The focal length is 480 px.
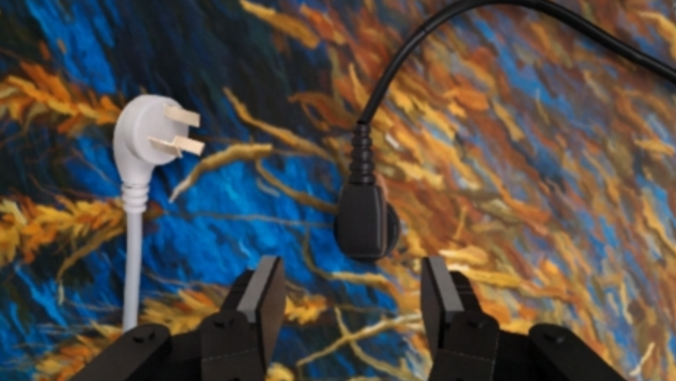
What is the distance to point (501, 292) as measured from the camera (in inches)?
10.02

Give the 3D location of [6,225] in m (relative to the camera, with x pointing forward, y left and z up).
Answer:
(0.267, 0.179, -0.020)

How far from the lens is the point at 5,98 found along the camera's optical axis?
9.99 inches

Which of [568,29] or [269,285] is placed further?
[568,29]

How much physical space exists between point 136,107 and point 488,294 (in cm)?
20.0

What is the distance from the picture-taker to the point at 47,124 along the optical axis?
0.255 m

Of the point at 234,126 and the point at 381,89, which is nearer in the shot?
the point at 381,89

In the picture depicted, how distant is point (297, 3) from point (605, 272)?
8.33 inches

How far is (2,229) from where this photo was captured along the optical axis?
0.268m

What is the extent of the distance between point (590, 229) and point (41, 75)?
0.292 m

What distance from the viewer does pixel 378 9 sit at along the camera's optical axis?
0.761 feet

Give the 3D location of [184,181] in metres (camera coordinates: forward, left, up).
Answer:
(0.255, 0.080, 0.004)

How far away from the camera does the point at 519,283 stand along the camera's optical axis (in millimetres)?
251

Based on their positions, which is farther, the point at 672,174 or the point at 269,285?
the point at 672,174

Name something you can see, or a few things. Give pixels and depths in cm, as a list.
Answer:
- white power cord plug (156, 137): 23.0 cm
- black power cord plug (370, 210): 20.7 cm

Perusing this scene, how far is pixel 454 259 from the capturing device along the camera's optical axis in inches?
9.94

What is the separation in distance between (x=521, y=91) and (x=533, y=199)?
5.5 centimetres

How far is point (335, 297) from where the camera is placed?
26.2 cm
